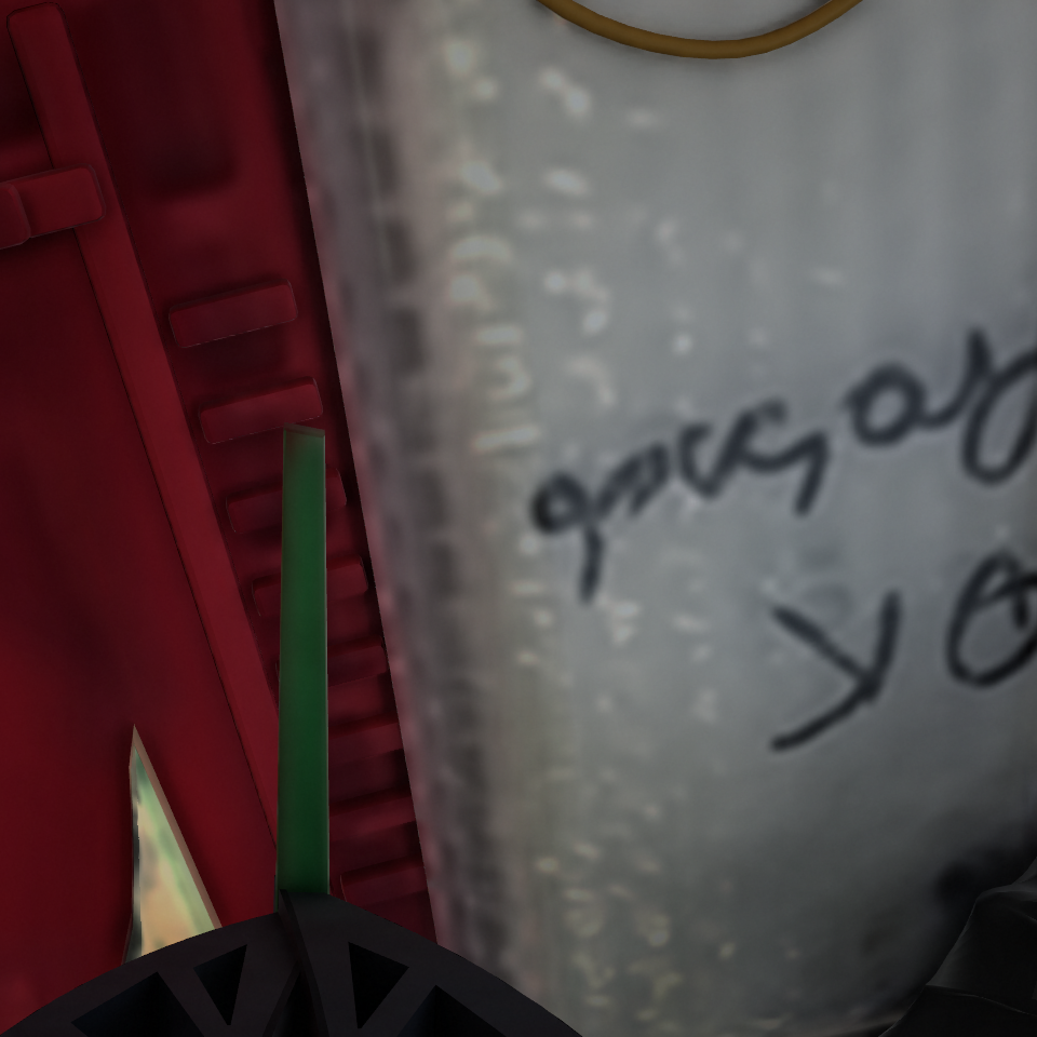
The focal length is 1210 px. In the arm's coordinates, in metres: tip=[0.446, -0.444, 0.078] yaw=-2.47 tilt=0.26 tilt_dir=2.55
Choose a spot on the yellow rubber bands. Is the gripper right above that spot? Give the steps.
Yellow rubber bands: pixel (638, 35)
Where the gripper would land: (278, 716)
Offset right in the picture ≈ 0.034 m
Offset up in the picture ≈ 0.083 m
Picture right, in the arm's axes = (cos(yaw), sin(yaw)) = (cos(-2.47), sin(-2.47)) = (-0.783, -0.622)
Picture up, in the arm's axes = (-sin(yaw), cos(yaw)) = (0.622, -0.783)
Move = offset right · picture right + offset up · picture up = 0.034 · (-0.783, -0.622) + 0.083 · (0.622, -0.783) = (0.025, -0.086) m
New position = tip + move = (0.446, -0.444) + (0.025, -0.086) = (0.471, -0.530) m
Length of the move = √(0.025² + (-0.086)²) = 0.090 m
Lined up (within 0.02 m)? 0.090 ≥ 0.02, so no
